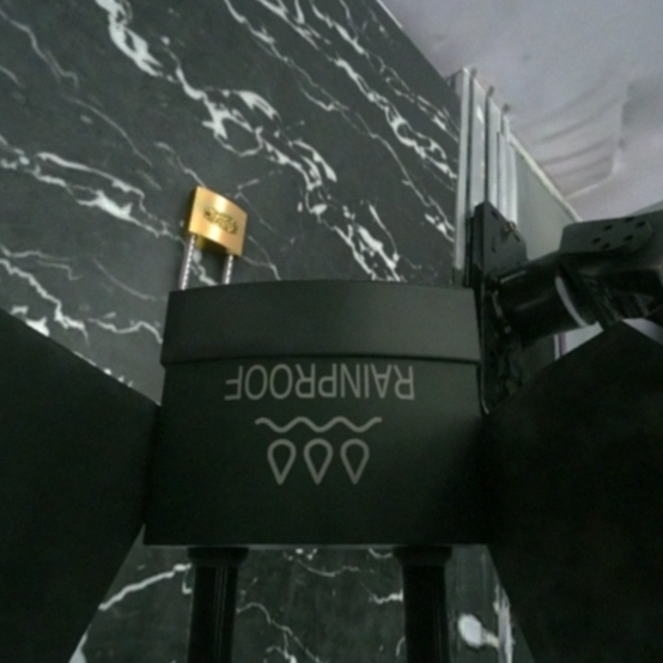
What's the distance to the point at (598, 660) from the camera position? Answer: Approx. 5.5 cm.
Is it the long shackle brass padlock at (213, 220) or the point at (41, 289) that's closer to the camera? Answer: The point at (41, 289).
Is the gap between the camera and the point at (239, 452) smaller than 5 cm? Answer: No.
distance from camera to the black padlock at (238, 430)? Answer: Approx. 9.0 cm.
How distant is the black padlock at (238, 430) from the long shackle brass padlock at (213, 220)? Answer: Approx. 18.6 cm.
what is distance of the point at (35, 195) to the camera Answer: Approx. 21.5 cm.
